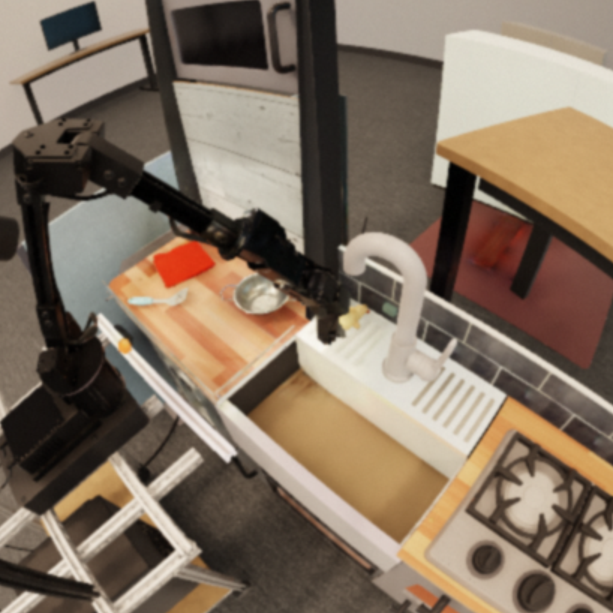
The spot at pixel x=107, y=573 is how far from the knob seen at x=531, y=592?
22 inches

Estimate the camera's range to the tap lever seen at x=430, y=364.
20 inches

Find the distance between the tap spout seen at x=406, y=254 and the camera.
16 inches

